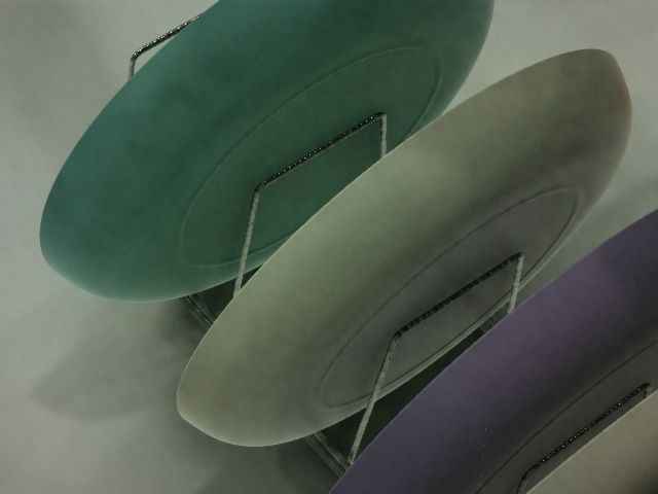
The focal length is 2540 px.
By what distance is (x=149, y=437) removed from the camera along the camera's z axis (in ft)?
3.21

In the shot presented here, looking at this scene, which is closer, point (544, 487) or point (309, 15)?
point (544, 487)

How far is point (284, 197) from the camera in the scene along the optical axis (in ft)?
3.08

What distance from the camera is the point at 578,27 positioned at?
3.550ft

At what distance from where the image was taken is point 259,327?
82.7cm

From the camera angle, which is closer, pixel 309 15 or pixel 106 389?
pixel 309 15

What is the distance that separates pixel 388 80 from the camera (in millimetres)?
912

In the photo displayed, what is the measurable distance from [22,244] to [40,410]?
75 mm

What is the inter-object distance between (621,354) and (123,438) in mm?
244

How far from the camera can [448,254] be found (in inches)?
33.37

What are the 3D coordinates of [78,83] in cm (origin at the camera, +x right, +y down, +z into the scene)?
(-10.4, -6.8, 105.8)

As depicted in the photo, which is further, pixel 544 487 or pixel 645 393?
pixel 645 393

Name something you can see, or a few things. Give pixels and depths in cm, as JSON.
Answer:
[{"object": "beige plate", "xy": [552, 110], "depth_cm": 83.6}, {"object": "wire plate rack", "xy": [319, 438], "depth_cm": 96.7}]

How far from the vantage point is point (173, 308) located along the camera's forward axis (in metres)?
1.01

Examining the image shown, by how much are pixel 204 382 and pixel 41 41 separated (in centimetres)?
26.4

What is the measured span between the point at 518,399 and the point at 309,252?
0.08 metres

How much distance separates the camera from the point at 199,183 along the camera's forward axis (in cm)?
87.8

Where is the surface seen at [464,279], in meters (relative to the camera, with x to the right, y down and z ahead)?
(0.047, 0.011, 0.890)
